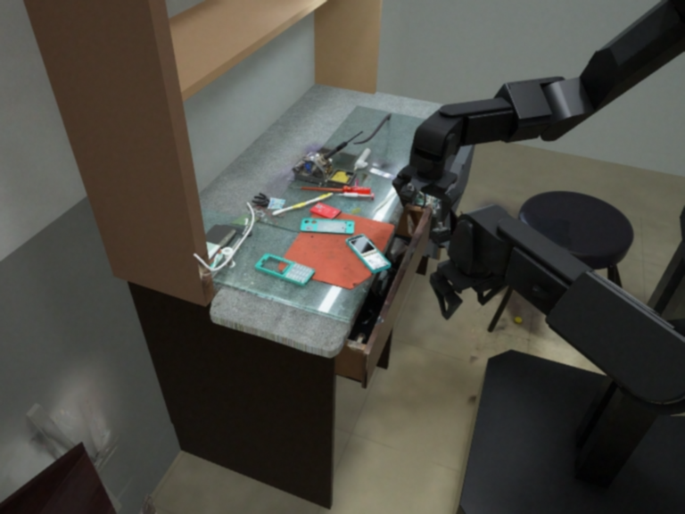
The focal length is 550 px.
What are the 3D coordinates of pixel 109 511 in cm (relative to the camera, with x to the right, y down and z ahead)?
(-37.0, 40.4, 87.6)

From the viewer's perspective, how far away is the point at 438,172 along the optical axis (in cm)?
111.2

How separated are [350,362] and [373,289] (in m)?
0.26

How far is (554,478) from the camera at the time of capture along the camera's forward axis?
1400 mm

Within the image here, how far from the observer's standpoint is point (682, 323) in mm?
598

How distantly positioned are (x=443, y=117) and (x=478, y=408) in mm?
859

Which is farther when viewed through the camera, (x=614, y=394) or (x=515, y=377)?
(x=515, y=377)

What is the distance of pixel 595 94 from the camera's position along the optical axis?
43.89 inches

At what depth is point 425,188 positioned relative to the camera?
112.9cm

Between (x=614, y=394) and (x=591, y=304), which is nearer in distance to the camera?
(x=591, y=304)

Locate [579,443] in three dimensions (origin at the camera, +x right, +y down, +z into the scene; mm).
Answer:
(626, 494, 1459)

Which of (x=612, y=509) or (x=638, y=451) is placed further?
(x=638, y=451)

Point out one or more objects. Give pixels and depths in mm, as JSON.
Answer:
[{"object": "orange mat", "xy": [321, 249], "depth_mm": 1254}, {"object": "teal back cover", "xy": [323, 224], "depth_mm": 1320}, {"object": "soldering iron stand", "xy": [314, 161], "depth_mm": 1440}]

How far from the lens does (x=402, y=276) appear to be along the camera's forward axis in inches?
49.49

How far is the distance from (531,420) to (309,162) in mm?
931

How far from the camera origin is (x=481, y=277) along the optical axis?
0.87 m

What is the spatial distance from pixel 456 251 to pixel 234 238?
600 mm

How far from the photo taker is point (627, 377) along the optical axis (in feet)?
1.98
